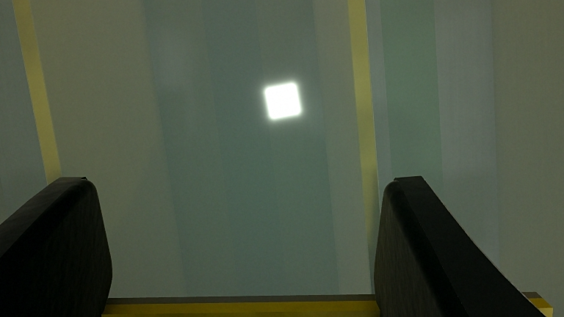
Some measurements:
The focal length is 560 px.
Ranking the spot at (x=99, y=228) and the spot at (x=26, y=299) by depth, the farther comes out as the spot at (x=99, y=228).
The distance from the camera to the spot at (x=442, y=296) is 0.061 m.
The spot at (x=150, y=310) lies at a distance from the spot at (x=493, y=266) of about 0.053 m.
